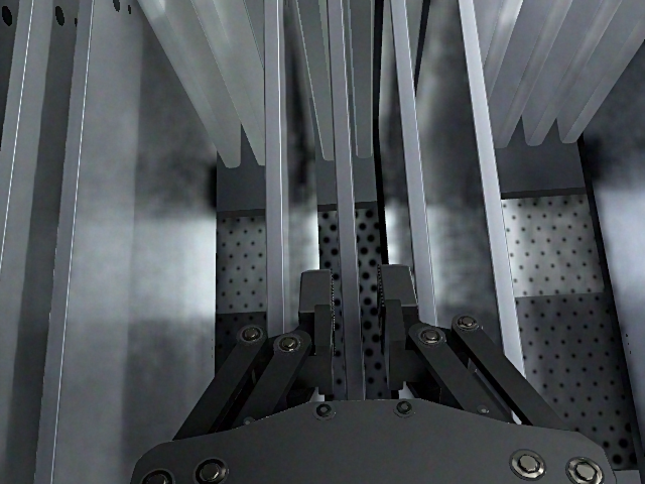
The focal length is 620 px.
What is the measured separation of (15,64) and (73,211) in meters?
0.063

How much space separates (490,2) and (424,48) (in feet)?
0.156

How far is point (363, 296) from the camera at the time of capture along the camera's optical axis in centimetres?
40.7

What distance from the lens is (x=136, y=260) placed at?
256mm

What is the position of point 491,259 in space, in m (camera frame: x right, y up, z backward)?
(0.051, -0.005, -0.186)

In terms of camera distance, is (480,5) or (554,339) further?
(554,339)

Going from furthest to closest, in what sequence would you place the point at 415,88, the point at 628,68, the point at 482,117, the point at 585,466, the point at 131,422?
the point at 415,88 > the point at 628,68 > the point at 131,422 > the point at 482,117 > the point at 585,466

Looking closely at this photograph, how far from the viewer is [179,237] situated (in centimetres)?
32.3

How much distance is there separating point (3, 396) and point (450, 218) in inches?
7.47

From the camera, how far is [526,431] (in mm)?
122

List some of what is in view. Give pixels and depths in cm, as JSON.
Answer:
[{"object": "thin grey panel", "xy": [358, 381], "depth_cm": 17.8}]

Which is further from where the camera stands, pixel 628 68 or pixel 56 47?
pixel 628 68

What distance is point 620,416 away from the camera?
372 mm

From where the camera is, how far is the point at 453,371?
0.455 ft

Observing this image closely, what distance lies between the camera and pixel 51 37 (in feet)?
0.793

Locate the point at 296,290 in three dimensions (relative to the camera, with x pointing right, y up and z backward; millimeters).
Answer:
(-9, -18, -229)

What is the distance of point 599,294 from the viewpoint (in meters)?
0.395

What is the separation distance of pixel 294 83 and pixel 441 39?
2.71 inches
